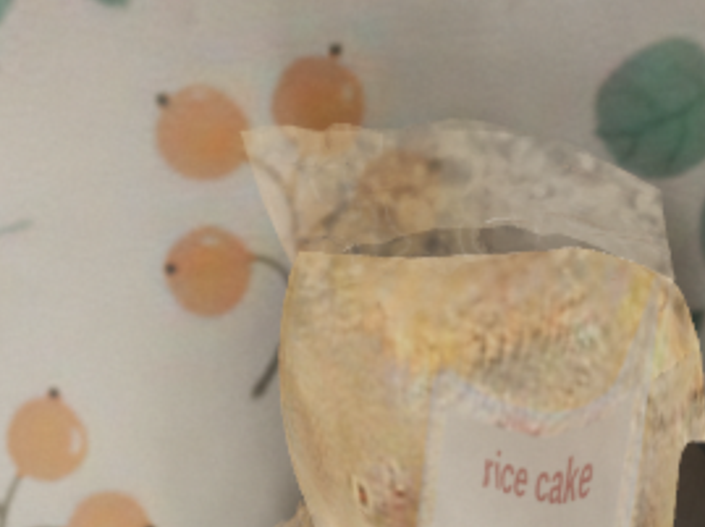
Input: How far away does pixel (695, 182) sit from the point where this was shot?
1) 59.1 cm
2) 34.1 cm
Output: 2) 34.1 cm
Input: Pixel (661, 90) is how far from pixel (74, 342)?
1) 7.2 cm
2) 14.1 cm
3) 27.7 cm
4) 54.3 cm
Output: 2) 14.1 cm
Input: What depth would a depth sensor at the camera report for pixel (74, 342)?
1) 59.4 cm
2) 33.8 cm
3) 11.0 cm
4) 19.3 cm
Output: 2) 33.8 cm
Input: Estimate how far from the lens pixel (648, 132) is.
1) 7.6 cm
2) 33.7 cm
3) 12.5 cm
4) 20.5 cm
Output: 2) 33.7 cm
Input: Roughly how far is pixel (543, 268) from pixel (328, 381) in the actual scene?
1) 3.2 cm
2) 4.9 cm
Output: 2) 4.9 cm
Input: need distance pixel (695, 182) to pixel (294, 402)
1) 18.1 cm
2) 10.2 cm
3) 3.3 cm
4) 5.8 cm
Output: 2) 10.2 cm
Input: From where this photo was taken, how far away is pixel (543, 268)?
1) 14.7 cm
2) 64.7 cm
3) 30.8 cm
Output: 3) 30.8 cm
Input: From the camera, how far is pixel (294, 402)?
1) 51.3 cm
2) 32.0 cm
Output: 2) 32.0 cm
